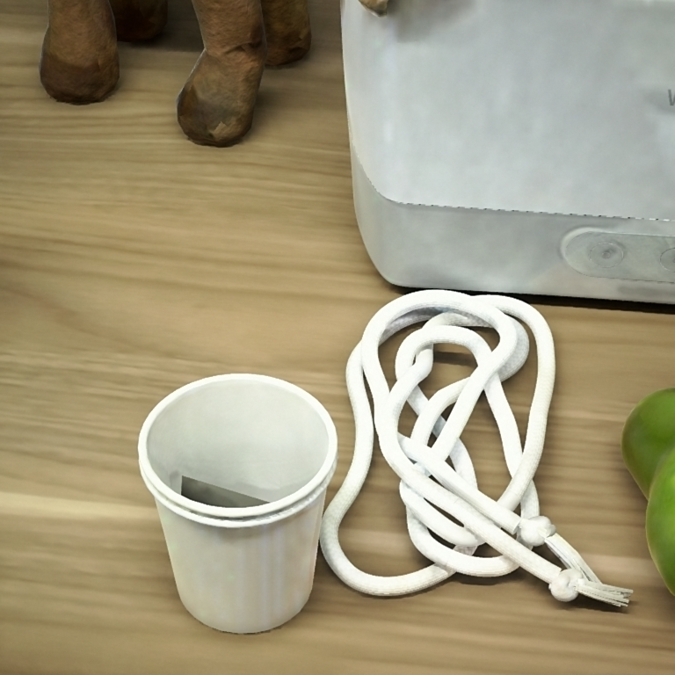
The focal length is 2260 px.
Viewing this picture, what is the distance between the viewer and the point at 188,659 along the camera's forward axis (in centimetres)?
72.0

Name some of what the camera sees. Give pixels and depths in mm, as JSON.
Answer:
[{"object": "brown moose plush", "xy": [226, 29], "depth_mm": 882}, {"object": "white rope", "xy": [468, 499], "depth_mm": 743}, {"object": "white cup", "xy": [214, 431], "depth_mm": 730}]

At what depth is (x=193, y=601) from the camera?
0.72m

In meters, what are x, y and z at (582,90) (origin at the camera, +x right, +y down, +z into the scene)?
(0.083, -0.083, 0.764)

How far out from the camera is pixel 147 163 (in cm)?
90.5

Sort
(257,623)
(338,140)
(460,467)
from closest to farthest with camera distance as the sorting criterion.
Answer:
(257,623), (460,467), (338,140)

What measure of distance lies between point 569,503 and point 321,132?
223 millimetres

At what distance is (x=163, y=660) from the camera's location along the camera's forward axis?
2.360 feet

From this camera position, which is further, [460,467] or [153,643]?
[460,467]

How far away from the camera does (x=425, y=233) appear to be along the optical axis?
820 millimetres

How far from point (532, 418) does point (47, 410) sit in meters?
0.17

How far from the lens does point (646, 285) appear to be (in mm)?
826

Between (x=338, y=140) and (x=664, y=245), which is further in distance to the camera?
(x=338, y=140)

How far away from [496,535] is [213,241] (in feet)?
0.65

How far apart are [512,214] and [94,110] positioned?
0.21 metres

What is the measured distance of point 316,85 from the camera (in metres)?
0.94

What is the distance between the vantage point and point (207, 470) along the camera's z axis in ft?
2.42

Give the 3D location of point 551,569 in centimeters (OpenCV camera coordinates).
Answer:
(6.9, 7.5, 72.9)
